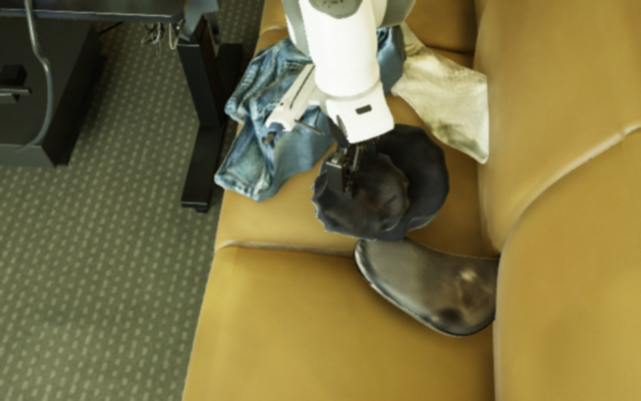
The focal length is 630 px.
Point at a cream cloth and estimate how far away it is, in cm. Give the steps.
Pixel: (438, 99)
Edge pixels: (423, 122), (461, 66)
Apparent size = sqrt((461 - 423)^2 + (122 - 66)^2) = 68 px
Actual size: about 13.5 cm
Depth = focal length * actual size / apparent size = 630 * 13.5 / 68 = 125.1 cm
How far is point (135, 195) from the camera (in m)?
1.74
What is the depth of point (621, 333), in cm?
68.3
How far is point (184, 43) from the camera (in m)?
1.48
